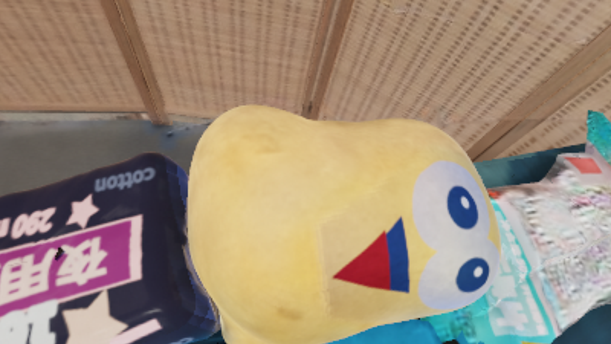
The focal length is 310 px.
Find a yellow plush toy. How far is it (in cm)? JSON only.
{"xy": [287, 182], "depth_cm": 11.4}
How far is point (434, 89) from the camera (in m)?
0.776
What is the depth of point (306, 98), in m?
1.004
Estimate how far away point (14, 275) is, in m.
0.127
